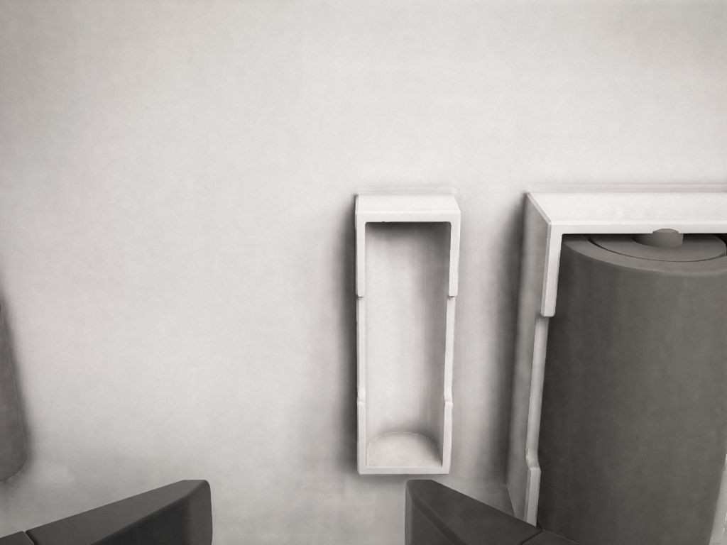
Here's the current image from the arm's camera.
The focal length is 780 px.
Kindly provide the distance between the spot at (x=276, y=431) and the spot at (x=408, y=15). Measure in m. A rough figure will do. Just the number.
0.09
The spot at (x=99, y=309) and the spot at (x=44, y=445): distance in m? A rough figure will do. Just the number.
0.04
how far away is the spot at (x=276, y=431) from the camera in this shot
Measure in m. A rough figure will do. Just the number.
0.17
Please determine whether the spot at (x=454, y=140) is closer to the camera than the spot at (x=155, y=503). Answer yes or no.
No.
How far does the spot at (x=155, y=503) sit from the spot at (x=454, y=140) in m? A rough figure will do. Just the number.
0.08
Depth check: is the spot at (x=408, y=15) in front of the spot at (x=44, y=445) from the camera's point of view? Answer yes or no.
Yes.
